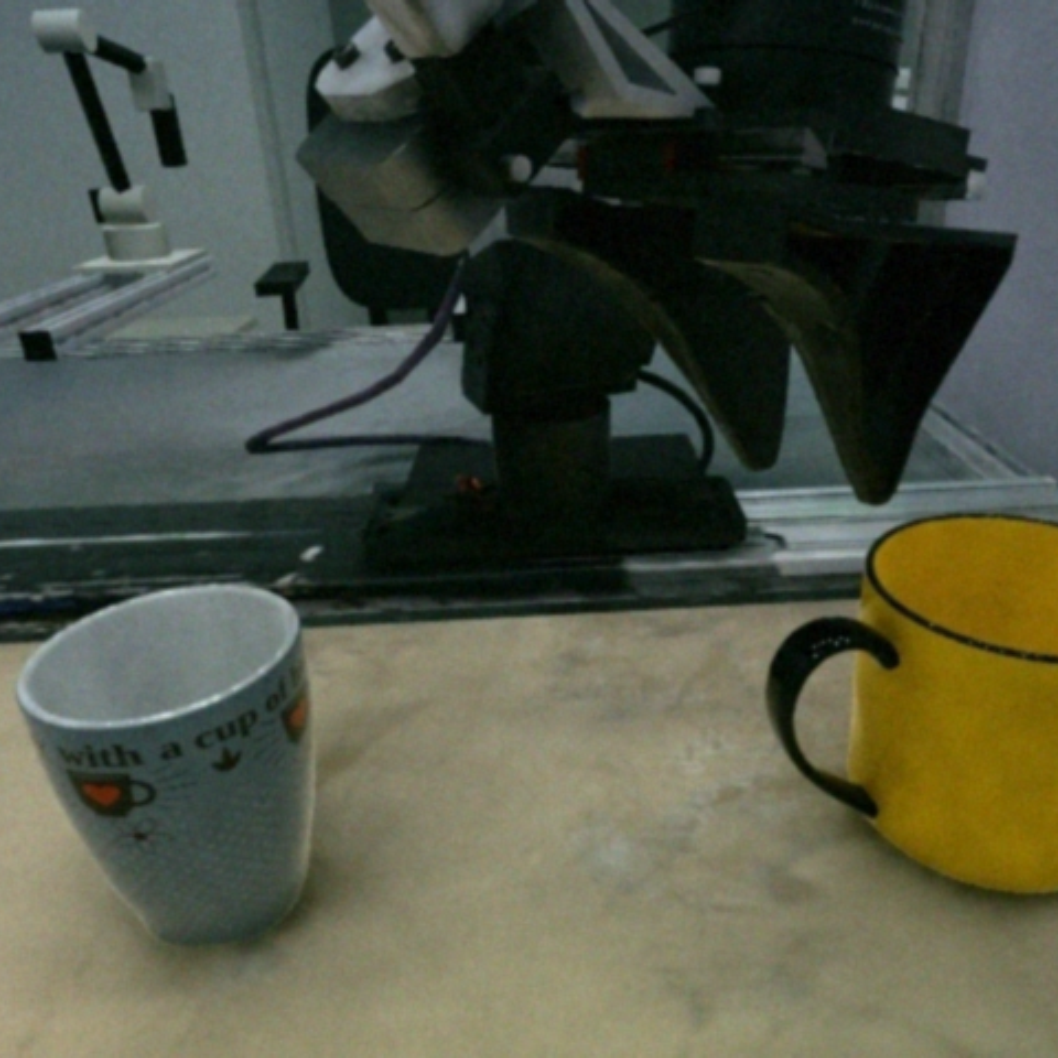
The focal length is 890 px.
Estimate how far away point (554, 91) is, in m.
0.157
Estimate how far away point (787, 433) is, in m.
0.633
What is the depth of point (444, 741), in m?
0.335
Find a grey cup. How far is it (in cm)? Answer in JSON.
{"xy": [221, 803], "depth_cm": 22.2}
